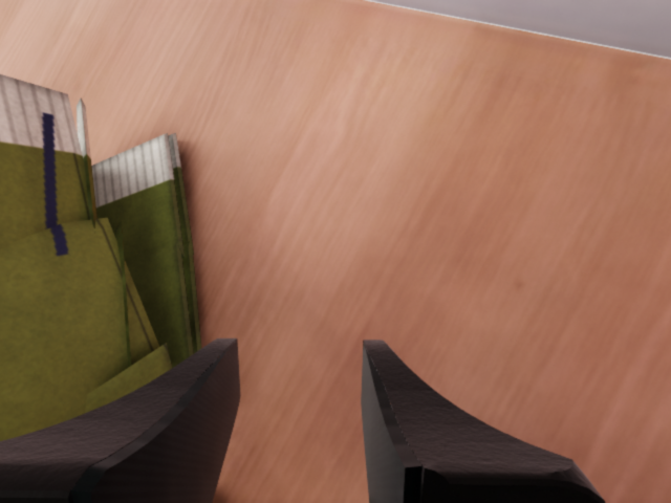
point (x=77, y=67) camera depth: 32.3 cm.
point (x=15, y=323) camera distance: 15.2 cm.
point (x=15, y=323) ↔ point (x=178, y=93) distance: 18.7 cm.
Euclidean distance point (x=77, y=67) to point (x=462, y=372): 37.1 cm.
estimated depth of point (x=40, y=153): 17.8 cm.
